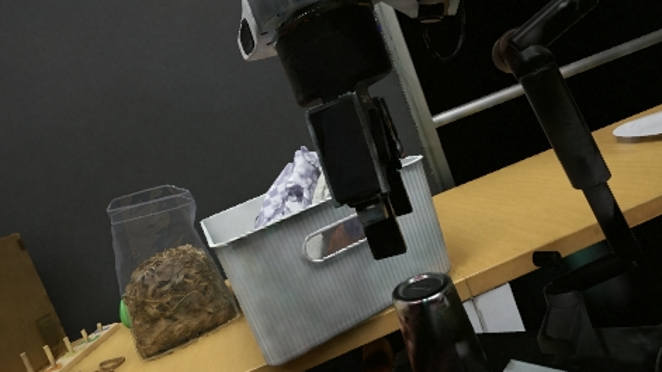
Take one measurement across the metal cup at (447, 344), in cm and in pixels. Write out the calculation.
Real size ≈ 5.4 cm
Edges: (410, 361), (474, 332)
Apparent size = √((474 − 410)² + (361 − 332)²) = 70 px
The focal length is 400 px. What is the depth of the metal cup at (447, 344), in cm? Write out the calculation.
Distance from the camera = focal length × real size ÷ apparent size = 400 × 5.4 ÷ 70 = 30.9 cm
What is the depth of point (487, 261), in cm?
52.5
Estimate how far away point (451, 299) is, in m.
0.293
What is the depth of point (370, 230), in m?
0.250
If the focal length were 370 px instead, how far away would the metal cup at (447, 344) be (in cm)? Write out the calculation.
Distance from the camera = focal length × real size ÷ apparent size = 370 × 5.4 ÷ 70 = 28.5 cm
